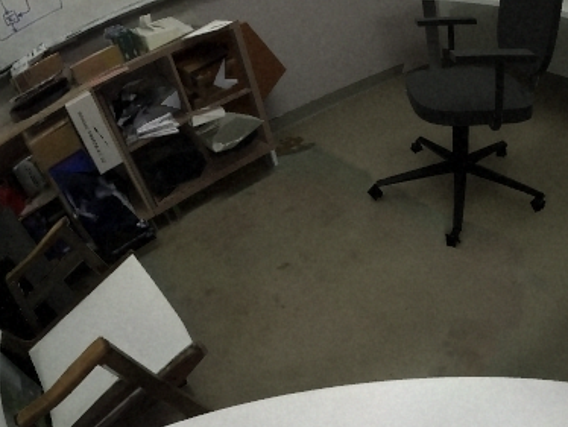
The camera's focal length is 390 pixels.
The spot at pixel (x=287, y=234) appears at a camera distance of 1.65 meters.
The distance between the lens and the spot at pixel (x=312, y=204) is 1.78 meters.
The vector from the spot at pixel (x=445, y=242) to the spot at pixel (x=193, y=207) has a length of 1.27 meters.
